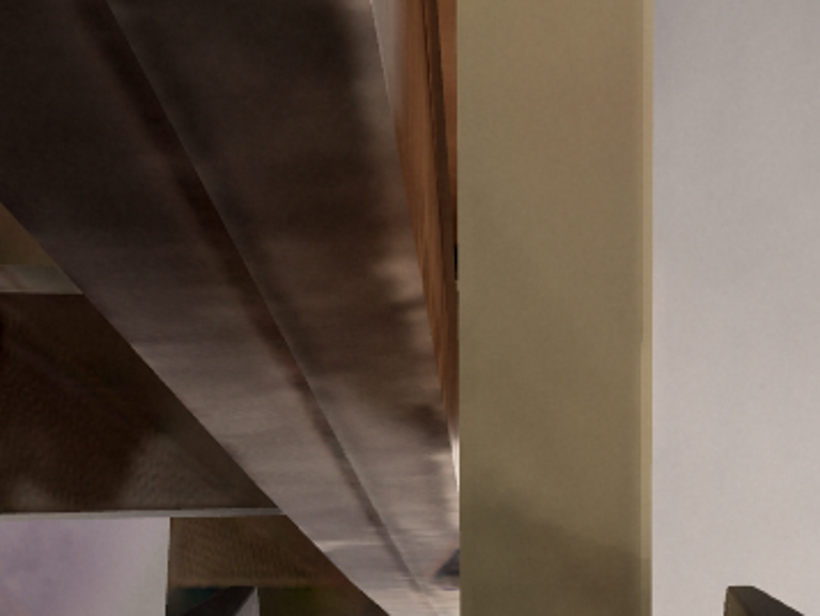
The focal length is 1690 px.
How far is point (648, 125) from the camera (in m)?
0.15
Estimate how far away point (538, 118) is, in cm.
15.0
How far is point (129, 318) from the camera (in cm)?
22.7
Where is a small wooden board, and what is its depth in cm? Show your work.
Pixel: (534, 150)
Endpoints: (459, 303), (652, 303)
Size in the image = 652 − 459 = 193 px
Physical size ≈ 1.7 cm
Depth = focal length × physical size ÷ size in the image = 1690 × 1.7 ÷ 193 = 14.9 cm
